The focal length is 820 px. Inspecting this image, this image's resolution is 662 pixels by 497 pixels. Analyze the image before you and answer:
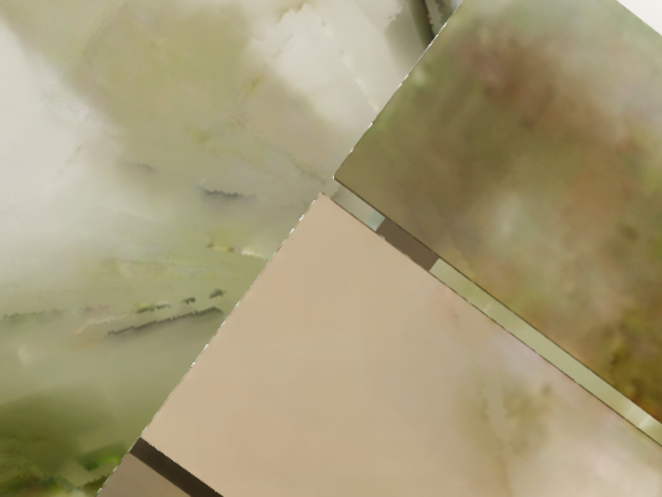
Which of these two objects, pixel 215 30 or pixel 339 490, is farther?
pixel 215 30

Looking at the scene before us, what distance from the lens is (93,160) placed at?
22.13 inches

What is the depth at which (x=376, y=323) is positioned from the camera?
0.749 feet

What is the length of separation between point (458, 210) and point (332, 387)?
0.199 feet

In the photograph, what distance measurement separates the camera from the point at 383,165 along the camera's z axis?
22.5 centimetres

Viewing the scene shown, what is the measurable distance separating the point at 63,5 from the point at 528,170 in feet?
1.405

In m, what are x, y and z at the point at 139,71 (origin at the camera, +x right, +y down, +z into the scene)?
(-0.131, -0.121, 0.558)

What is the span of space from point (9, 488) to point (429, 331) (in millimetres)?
460

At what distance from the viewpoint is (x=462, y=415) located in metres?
0.231

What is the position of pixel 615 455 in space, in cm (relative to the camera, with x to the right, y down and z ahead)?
(8.1, 5.9, 23.2)

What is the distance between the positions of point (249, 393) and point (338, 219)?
5.5 centimetres

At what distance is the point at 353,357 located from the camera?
0.752 ft

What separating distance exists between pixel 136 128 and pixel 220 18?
95mm

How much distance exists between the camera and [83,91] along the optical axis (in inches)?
21.98

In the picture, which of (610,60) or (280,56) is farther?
(280,56)

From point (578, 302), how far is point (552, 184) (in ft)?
0.111

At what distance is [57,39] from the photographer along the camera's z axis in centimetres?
55.5

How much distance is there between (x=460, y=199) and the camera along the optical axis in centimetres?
22.6

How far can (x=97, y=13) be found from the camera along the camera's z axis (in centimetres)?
55.4

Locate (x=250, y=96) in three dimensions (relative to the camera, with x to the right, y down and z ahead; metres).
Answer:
(-0.055, -0.104, 0.560)

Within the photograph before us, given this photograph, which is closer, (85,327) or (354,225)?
(354,225)
